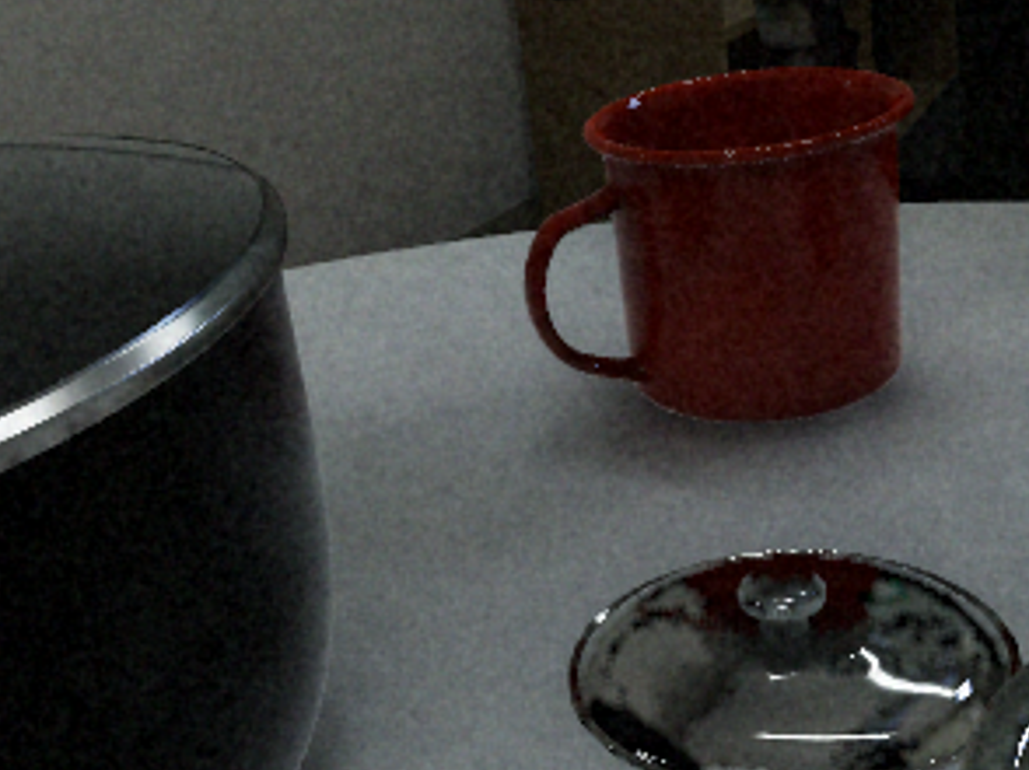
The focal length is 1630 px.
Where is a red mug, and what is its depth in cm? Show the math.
Location: (813, 316)
Edges: (535, 235), (899, 250)
Size in pixels = √((899 − 535)² + (250 − 235)²) = 364 px
True size ≈ 10.0 cm
Depth = focal length × true size / size in pixels = 1630 × 10.0 / 364 = 44.8 cm
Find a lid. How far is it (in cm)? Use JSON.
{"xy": [862, 663], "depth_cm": 32.9}
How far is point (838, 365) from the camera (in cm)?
44.9
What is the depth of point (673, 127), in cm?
50.0
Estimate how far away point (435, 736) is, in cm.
34.3
